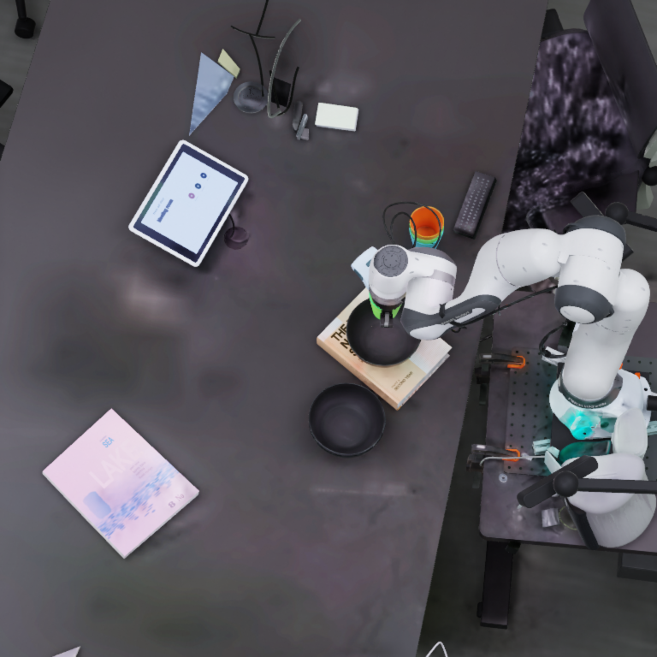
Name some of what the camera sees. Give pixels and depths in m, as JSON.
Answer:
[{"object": "black remote control", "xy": [485, 185], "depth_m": 4.837}, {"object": "grey round container", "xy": [246, 95], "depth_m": 4.945}, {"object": "white rectangular block", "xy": [349, 119], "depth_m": 4.907}, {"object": "light blue flat triangle", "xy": [208, 80], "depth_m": 4.959}, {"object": "black bowl", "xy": [348, 420], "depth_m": 4.609}, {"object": "white-framed tablet", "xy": [177, 227], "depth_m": 4.765}]

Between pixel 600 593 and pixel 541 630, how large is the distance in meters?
0.18

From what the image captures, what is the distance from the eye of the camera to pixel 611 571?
5238 mm

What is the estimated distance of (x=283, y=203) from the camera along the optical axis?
4.83 metres

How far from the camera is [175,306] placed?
473.2 cm

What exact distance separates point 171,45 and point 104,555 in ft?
4.25

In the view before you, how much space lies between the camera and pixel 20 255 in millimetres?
4783

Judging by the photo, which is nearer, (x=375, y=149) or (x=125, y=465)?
(x=125, y=465)

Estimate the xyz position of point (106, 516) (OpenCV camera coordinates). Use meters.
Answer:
(-0.491, 0.415, 4.519)

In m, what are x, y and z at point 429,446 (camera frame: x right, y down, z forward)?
(0.226, 0.265, 4.599)

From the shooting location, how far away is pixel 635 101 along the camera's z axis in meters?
4.84

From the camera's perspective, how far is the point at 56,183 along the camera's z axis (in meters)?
4.86

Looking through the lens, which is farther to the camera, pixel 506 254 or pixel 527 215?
pixel 527 215

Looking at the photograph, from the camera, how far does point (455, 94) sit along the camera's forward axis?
4.95m

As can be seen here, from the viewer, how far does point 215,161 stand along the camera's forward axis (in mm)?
4838

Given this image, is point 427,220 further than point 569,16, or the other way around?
point 569,16

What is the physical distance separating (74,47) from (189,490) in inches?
46.70

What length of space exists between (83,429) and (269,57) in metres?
1.05
